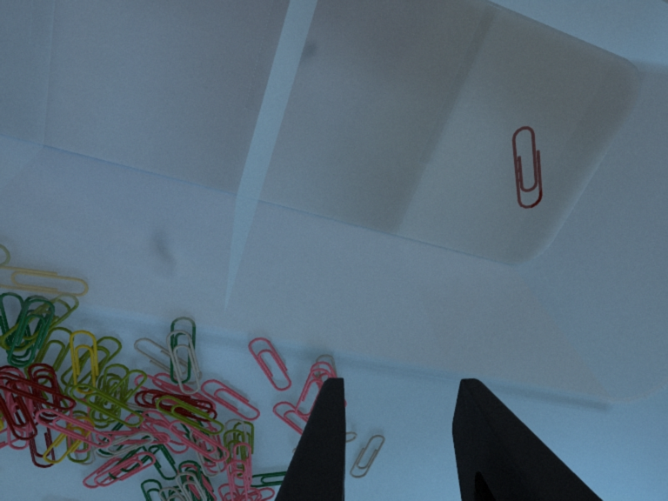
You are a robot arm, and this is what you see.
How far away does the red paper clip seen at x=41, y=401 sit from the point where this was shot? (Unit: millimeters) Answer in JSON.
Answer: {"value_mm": 172}
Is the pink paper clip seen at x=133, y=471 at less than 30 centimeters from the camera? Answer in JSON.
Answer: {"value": true}
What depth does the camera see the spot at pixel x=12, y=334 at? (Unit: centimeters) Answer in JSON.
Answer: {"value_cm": 16.5}
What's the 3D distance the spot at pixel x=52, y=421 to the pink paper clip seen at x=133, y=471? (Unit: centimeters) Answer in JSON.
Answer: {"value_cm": 4.1}
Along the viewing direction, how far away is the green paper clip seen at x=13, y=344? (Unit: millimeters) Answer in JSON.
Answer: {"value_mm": 157}
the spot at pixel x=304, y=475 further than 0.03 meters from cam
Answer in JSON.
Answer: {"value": true}
